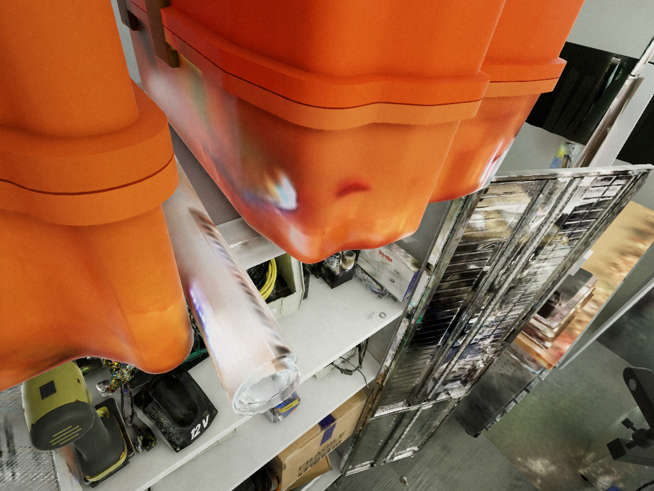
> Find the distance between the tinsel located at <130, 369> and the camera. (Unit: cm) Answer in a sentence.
The estimated depth of the tinsel located at <130, 369> from the camera is 54.4 cm.
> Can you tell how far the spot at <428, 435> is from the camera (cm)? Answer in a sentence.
The distance from the camera to the spot at <428, 435> is 157.2 cm.
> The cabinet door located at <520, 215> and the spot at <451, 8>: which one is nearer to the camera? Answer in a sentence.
Checking the cabinet door located at <520, 215> against the spot at <451, 8>, the one with less depth is the spot at <451, 8>.
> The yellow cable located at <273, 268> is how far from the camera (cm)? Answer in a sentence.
The camera sees the yellow cable located at <273, 268> at a depth of 71.8 cm.
